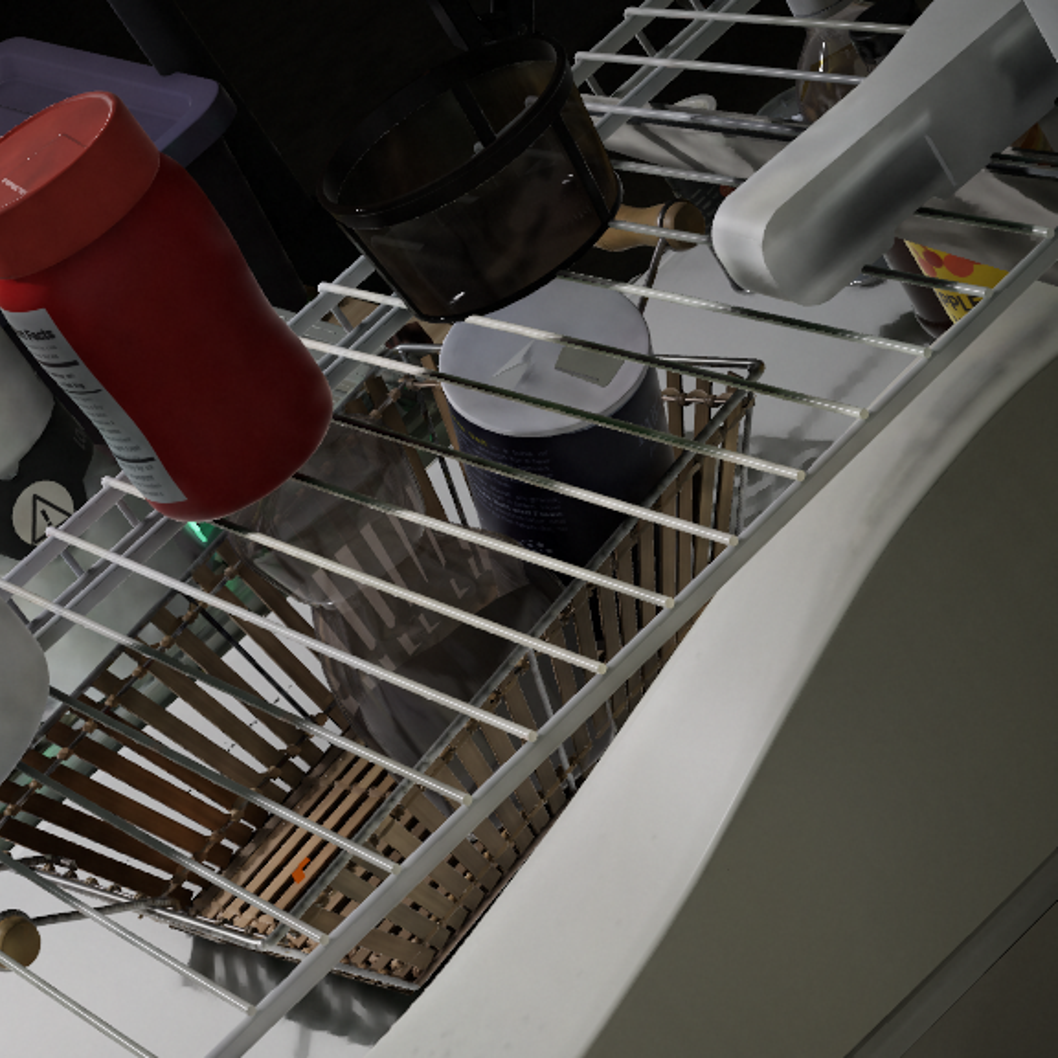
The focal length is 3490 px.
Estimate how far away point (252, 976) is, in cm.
146.7
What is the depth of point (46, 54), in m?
2.45
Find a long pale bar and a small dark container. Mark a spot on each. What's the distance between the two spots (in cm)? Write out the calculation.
Long pale bar: at (827, 210), depth ~ 97.0 cm
Small dark container: at (432, 186), depth ~ 105.8 cm
Difference across the image ~ 10.9 cm
Depth difference = 105.8 - 97.0 = 8.8 cm
Distance = sqrt(difference across the image**2 + depth difference**2) = sqrt(10.9**2 + 8.8**2) = 14.0 cm
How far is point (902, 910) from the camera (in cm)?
121.0
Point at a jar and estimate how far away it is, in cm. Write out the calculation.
Position in the image: (120, 333)
Edge pixels: (88, 417), (260, 287)
Size in the image = sqrt((260 - 88)**2 + (417 - 287)**2) = 216 px
Real size ~ 6.5 cm
Depth = focal length * real size / size in the image = 3490 * 6.5 / 216 = 105.0 cm
